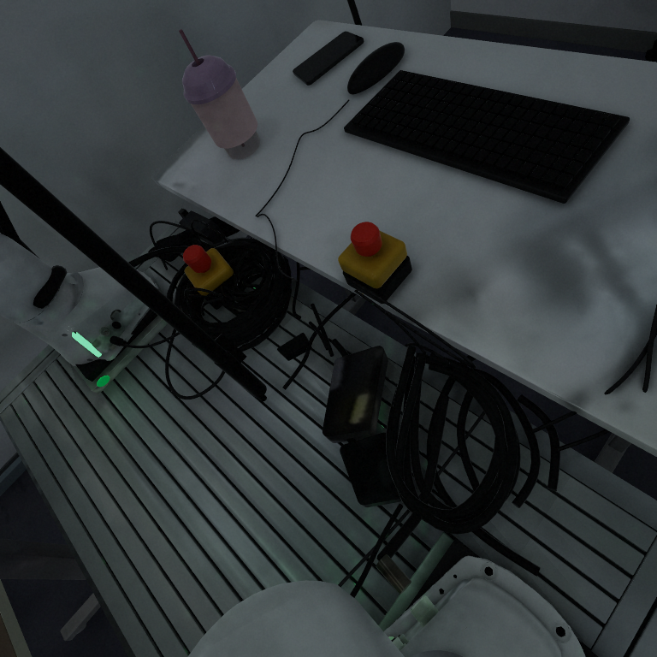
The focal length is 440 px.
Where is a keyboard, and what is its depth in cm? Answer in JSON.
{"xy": [481, 138], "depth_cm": 72.2}
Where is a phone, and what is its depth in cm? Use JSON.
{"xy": [316, 70], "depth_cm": 99.1}
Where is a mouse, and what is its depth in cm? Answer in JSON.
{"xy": [367, 79], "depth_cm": 90.0}
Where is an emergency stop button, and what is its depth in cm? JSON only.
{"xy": [207, 263], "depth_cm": 78.2}
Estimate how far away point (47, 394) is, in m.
0.866
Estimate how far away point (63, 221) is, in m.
0.370
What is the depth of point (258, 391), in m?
0.661
